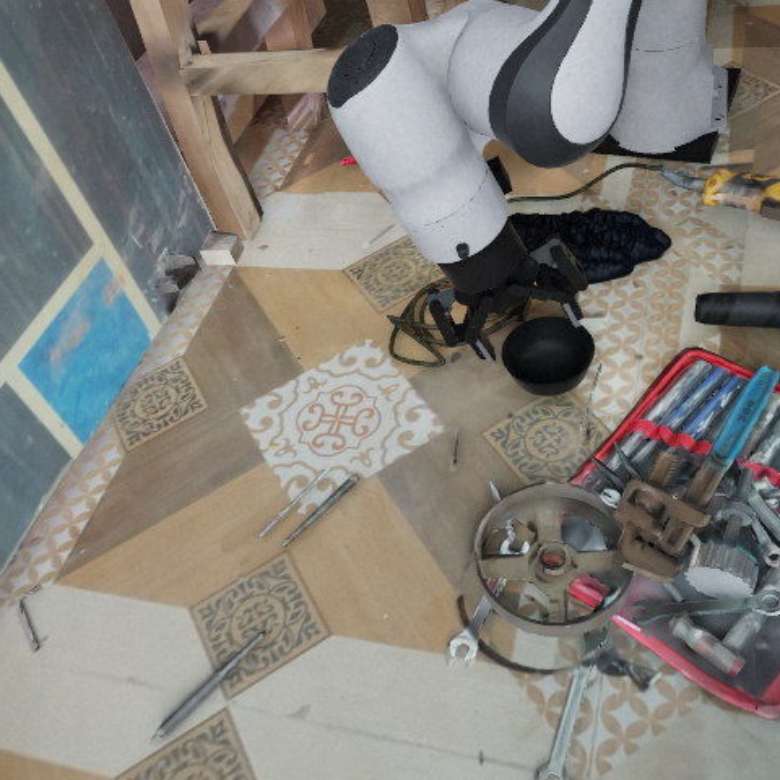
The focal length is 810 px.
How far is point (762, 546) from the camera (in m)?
0.715
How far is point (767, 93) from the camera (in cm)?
117.6
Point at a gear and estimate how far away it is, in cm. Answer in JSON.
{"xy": [709, 576], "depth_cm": 69.1}
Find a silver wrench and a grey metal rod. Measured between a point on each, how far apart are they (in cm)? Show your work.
Silver wrench: at (580, 684), depth ≈ 69.1 cm
Grey metal rod: at (335, 494), depth ≈ 85.9 cm
Offset across the image ≈ 27.0 cm
Depth offset = 85.9 - 69.1 = 16.8 cm
Total distance = √(offset across the image² + depth offset²) = √(27.0² + 16.8²) = 31.8 cm
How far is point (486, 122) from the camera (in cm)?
59.5
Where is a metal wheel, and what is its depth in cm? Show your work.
Location: (564, 564)
Edges: (535, 484), (570, 636)
Apparent size = √((570 - 535)² + (636 - 484)²) = 156 px
Physical size ≈ 15.1 cm
Depth = focal length × physical size / apparent size = 810 × 15.1 / 156 = 78.4 cm
